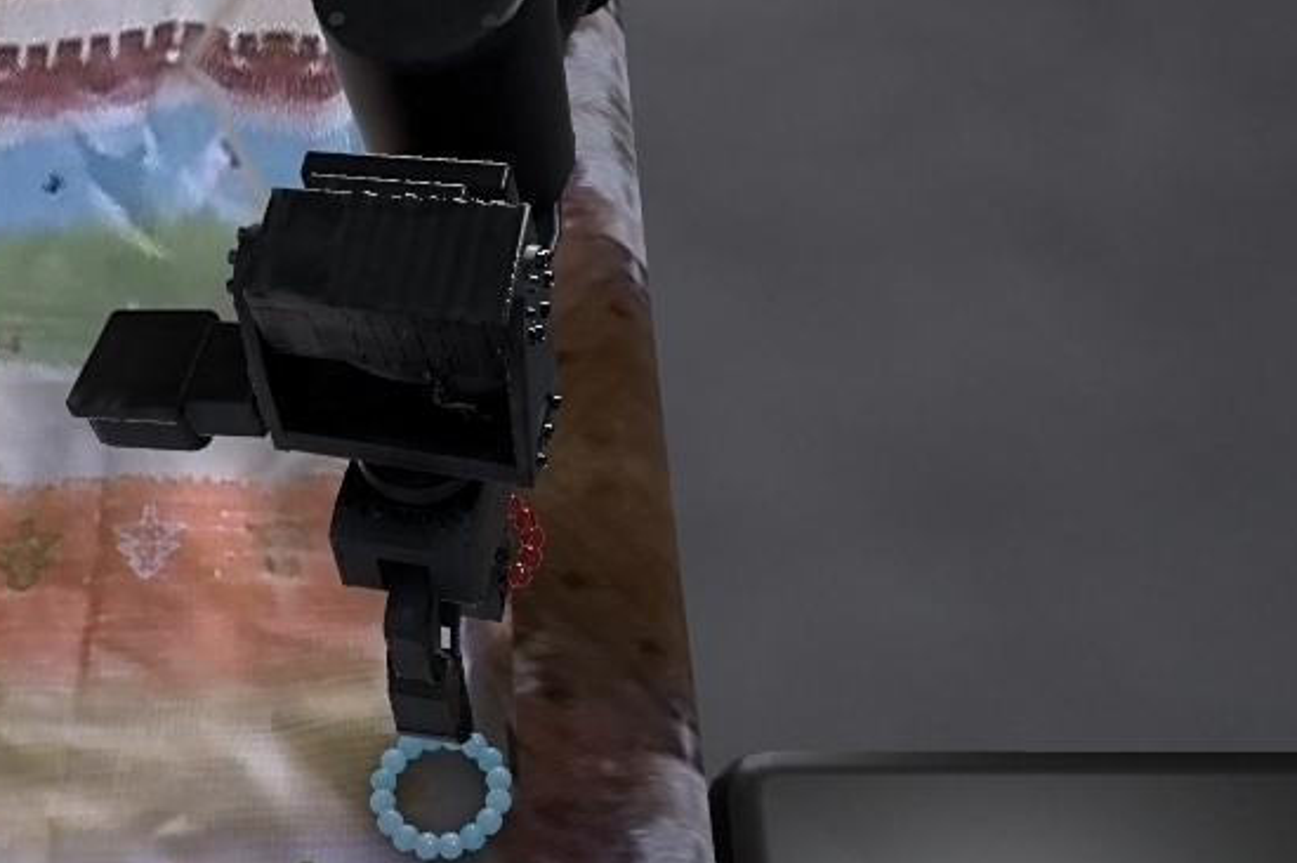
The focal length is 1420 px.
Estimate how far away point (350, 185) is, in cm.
45.3
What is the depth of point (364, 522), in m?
0.521
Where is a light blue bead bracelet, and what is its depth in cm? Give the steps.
Location: (453, 845)
Endpoints: (373, 795), (509, 795)
Size in pixels = 509 - 373 = 136 px
True size ≈ 6.6 cm
Distance from the camera = focal length × true size / size in pixels = 1420 × 6.6 / 136 = 68.9 cm
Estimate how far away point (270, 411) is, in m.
0.499
